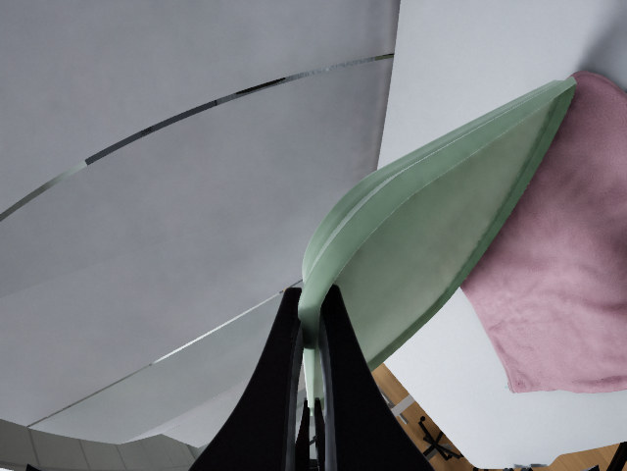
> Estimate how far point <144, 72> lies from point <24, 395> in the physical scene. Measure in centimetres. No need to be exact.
56
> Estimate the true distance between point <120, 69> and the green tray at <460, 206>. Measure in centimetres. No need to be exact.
27
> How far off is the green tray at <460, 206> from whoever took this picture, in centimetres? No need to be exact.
16
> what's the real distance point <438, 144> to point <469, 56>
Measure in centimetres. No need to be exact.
26
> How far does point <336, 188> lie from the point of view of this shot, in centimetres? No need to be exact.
47
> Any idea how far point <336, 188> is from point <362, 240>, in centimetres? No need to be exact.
41
